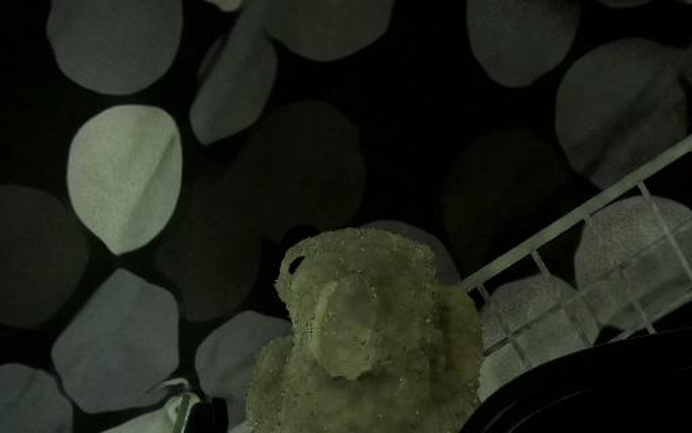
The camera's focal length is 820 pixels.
the white wire rack at pixel <569, 222> camera range - 35.0 centimetres
camera range to the surface at <49, 41> - 44.9 centimetres
the surface at <273, 168> / the white wire rack at pixel <569, 222> distance - 19.1 centimetres
the surface at <10, 280> depth - 47.6 centimetres
depth of the surface at <152, 303> - 47.8 centimetres
distance from camera to the surface at <646, 41> - 48.6 centimetres
